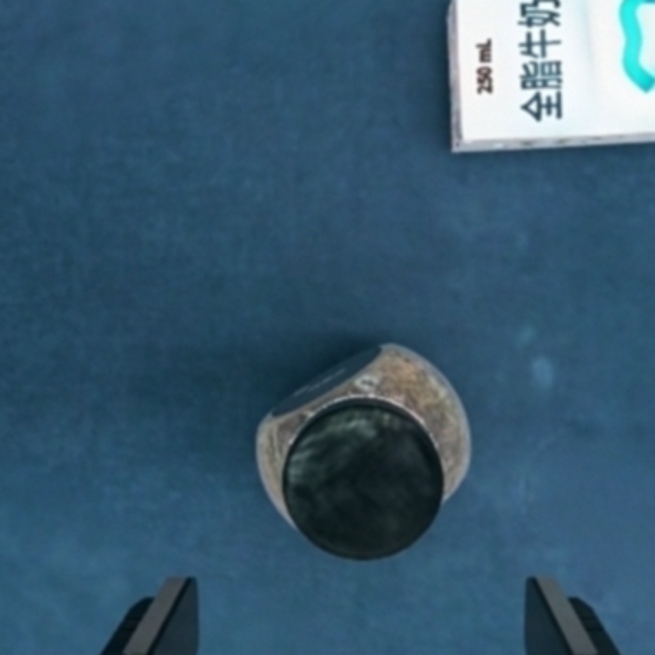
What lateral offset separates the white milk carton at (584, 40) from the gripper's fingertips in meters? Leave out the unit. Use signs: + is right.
+0.094
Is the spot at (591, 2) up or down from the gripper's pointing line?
up
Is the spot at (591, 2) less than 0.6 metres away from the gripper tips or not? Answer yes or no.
Yes
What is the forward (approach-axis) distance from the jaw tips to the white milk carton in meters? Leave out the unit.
0.137
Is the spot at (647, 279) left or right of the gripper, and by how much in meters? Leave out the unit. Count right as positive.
+0.143
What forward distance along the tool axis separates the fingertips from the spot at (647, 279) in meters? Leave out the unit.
0.180
